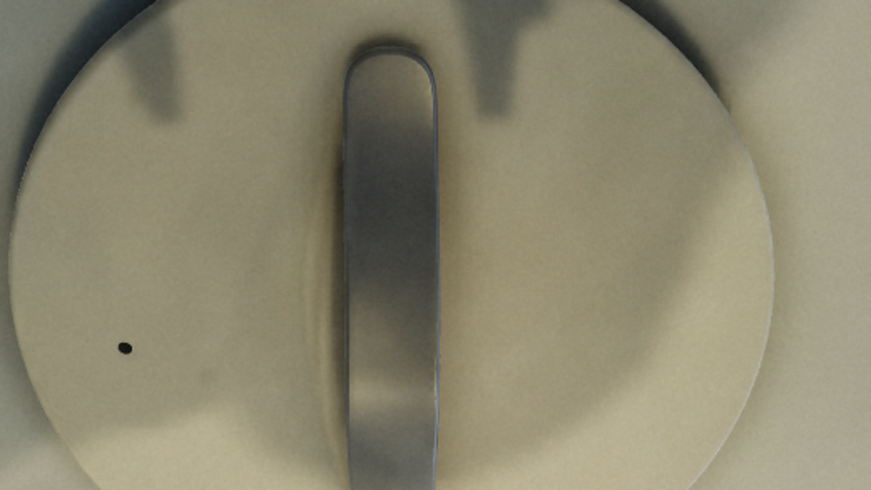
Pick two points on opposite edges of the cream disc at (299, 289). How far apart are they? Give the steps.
Actual size ~ 19.8 cm
Endpoints: (10, 289), (774, 289)
Apparent size = 774 - 10 = 764 px
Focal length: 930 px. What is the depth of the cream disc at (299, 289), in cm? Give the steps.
Distance from the camera = focal length * actual size / apparent size = 930 * 19.8 / 764 = 24.1 cm
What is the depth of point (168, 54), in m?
0.209
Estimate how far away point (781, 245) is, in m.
0.254
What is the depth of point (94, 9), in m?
0.219
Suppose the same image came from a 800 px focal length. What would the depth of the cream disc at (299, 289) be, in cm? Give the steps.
Distance from the camera = focal length * actual size / apparent size = 800 * 19.8 / 764 = 20.7 cm
